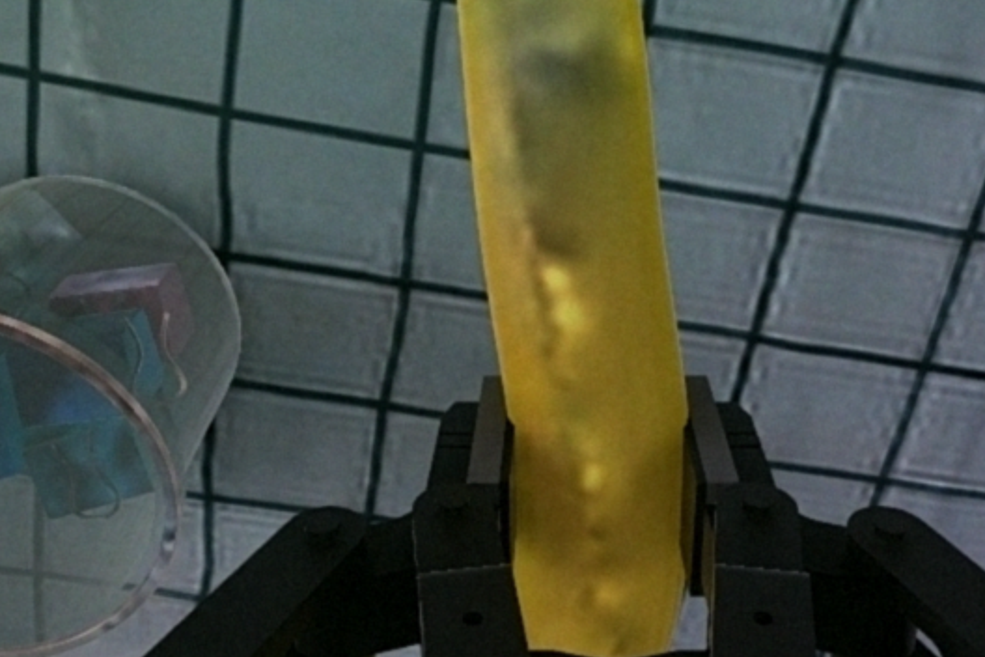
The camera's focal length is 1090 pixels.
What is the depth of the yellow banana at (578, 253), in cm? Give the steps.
Real size ≈ 2.9 cm
Edge pixels: (483, 263), (663, 245)
Size in pixels = √((663 − 483)² + (263 − 245)²) = 181 px
Depth = focal length × real size ÷ size in pixels = 1090 × 2.9 ÷ 181 = 17.5 cm
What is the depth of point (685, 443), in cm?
18.1
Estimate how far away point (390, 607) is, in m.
0.16
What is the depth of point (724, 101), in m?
0.27
